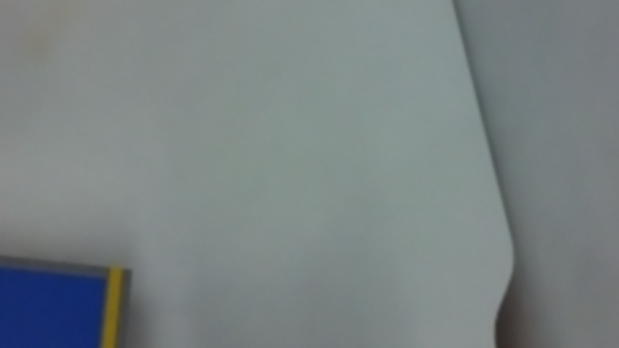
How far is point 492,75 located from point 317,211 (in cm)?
13.0

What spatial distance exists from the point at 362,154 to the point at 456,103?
0.07 m

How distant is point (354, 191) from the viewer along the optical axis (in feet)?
5.60

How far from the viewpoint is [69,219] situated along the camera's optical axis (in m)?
1.68

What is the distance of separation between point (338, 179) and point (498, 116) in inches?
3.95

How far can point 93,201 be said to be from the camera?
1682 millimetres

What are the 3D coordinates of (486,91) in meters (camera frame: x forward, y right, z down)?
(1.721, 0.105, -0.049)

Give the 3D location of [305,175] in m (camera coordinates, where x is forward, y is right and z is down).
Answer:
(1.706, -0.002, 0.001)

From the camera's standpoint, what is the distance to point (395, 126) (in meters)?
1.73

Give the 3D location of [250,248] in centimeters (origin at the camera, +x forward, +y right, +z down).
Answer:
(168.3, -3.4, 4.3)

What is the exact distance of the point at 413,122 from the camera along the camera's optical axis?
1728 millimetres

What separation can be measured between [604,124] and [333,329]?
0.800ft

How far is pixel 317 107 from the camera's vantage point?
1.72m

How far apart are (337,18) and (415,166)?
10.5 centimetres

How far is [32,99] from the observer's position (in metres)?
1.70

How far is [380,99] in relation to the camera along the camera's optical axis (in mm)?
1731

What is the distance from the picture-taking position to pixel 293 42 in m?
1.74
